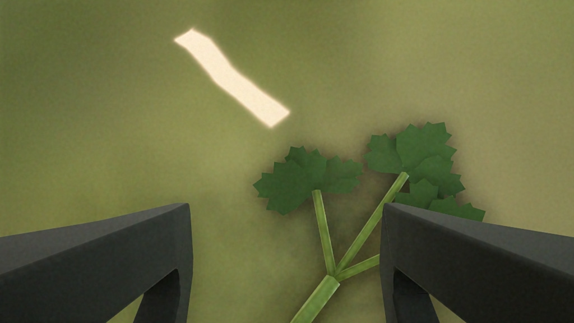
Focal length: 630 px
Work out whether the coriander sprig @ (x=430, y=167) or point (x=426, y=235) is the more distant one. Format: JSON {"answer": "coriander sprig @ (x=430, y=167)"}
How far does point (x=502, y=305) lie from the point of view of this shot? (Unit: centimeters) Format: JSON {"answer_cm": 5.9}
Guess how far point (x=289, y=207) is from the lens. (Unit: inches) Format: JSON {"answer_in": 5.9}
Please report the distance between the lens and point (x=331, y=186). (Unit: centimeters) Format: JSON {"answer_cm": 15.0}
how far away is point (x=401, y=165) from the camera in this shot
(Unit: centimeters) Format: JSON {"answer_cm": 15.4}
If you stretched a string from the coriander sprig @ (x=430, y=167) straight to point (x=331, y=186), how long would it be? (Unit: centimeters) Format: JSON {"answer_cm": 2.4}
